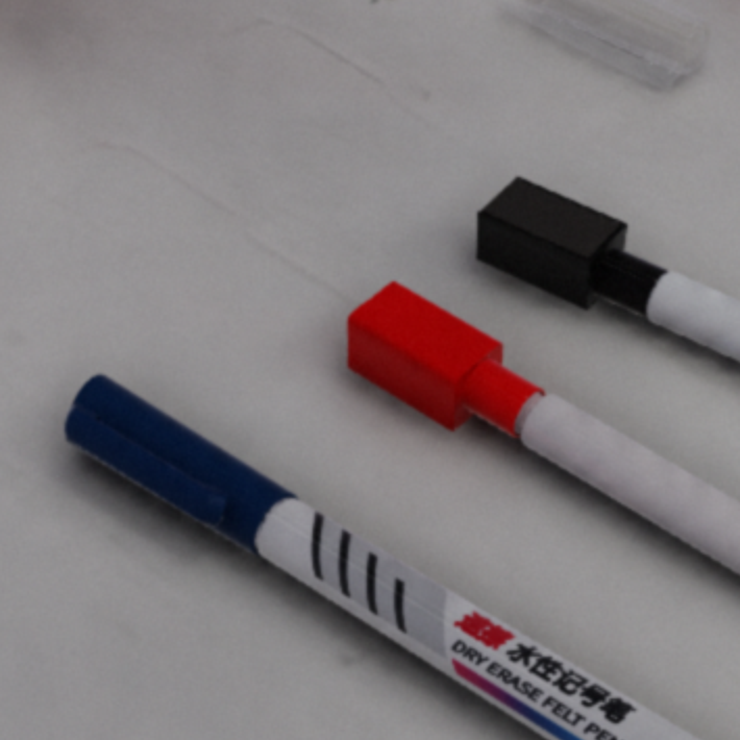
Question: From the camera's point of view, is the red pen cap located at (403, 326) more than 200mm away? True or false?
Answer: true

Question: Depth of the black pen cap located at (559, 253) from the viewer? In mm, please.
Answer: ~309mm

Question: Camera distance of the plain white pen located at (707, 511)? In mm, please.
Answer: ~267mm

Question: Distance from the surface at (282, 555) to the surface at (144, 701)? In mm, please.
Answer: ~29mm

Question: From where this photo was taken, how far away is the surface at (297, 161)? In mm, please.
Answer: ~349mm

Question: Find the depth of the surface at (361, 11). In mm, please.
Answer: ~386mm

